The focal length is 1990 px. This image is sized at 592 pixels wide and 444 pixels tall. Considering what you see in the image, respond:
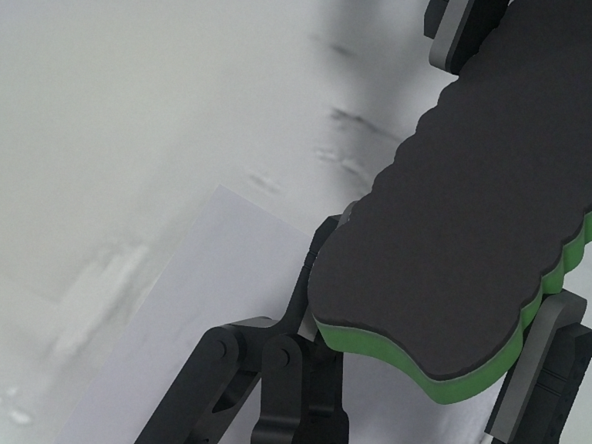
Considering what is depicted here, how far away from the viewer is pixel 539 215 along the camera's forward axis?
48.9 cm

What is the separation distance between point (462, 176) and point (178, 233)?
354 mm

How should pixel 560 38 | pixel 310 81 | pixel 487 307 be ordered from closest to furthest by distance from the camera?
1. pixel 487 307
2. pixel 560 38
3. pixel 310 81

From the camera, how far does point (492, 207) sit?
49.2cm

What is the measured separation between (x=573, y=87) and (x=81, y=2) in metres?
0.42

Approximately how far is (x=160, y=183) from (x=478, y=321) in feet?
1.28

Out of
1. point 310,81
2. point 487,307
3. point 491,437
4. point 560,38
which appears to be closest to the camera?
point 487,307

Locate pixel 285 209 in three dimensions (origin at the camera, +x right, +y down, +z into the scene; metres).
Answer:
(-0.004, -0.005, 0.840)

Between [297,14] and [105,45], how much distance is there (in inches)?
3.40

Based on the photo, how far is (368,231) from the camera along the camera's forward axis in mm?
495

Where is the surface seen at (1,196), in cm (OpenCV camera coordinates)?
(-12.7, -1.1, 85.6)

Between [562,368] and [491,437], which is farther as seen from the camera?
[491,437]

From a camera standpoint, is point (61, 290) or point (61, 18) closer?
point (61, 290)

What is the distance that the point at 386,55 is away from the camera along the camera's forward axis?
866mm

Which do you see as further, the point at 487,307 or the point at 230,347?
the point at 230,347

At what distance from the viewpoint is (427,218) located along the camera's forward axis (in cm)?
49.3

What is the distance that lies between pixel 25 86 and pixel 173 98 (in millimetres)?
67

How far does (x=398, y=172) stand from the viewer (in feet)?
1.65

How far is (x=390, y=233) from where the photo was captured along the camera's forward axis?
493mm

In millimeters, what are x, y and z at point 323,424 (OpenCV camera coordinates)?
(7, 54, 530)

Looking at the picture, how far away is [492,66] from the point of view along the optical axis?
51.9 centimetres

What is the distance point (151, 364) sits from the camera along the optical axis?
0.82m

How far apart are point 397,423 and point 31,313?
0.528 ft
